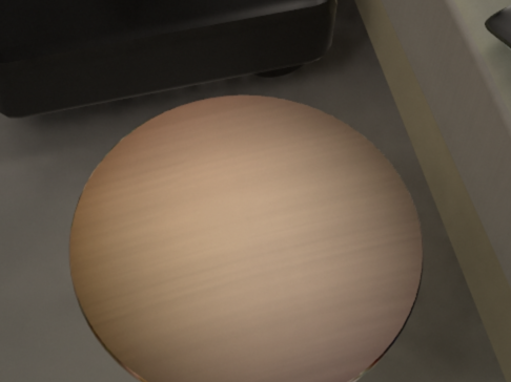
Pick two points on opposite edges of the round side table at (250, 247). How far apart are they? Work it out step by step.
Physical span ≈ 44.9 cm
Opposite edges: (69, 247), (423, 247)
Span in the image = 423 - 69 = 354 px
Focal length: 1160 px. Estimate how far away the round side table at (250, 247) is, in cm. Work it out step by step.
Distance = focal length * physical span / span in the image = 1160 * 44.9 / 354 = 147.1 cm
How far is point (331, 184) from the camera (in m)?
1.521
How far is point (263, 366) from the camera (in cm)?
138.6
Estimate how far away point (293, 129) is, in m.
1.565
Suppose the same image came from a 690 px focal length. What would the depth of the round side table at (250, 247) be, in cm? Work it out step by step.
Distance = focal length * physical span / span in the image = 690 * 44.9 / 354 = 87.5 cm
